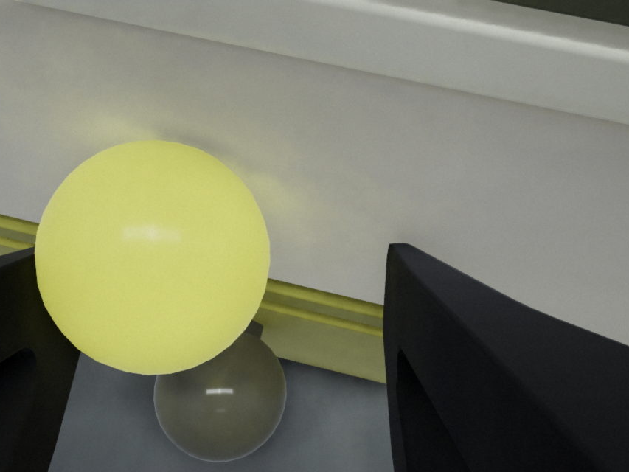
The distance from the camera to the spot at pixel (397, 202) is 74mm.
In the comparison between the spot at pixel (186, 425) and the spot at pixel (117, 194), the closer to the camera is the spot at pixel (117, 194).
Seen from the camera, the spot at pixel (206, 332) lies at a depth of 67mm.
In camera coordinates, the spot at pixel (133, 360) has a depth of 67mm.
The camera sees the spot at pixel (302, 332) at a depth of 133mm.
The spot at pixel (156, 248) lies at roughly 62mm from the camera.
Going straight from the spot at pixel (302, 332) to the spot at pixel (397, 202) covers 66mm.
